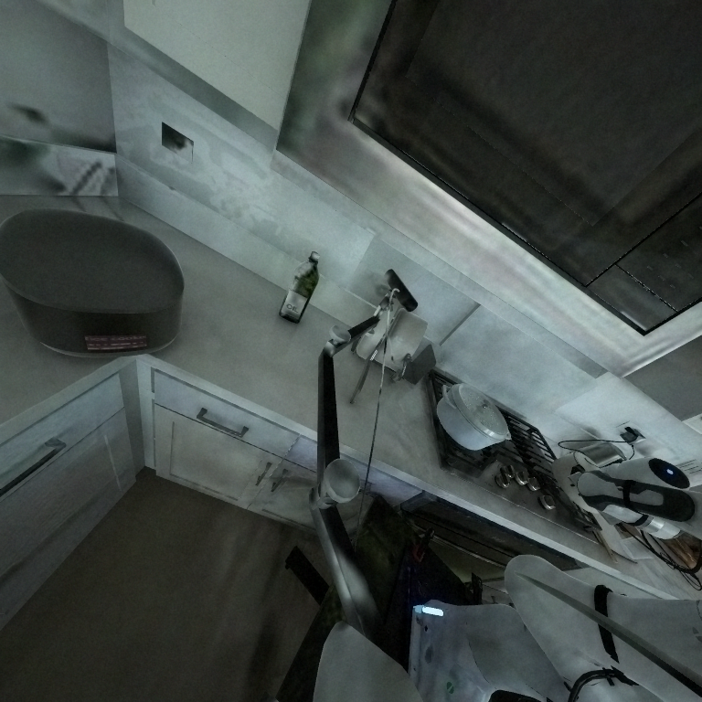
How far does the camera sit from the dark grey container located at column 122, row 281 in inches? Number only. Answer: 17.3
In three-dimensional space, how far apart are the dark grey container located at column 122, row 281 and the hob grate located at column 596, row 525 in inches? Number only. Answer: 66.8
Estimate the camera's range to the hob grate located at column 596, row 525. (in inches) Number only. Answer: 34.6
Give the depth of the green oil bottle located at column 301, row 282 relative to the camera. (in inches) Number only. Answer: 32.2
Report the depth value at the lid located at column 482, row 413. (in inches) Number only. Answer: 32.1
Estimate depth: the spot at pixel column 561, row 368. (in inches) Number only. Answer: 43.0
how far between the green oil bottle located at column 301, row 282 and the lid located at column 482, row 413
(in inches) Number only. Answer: 32.1
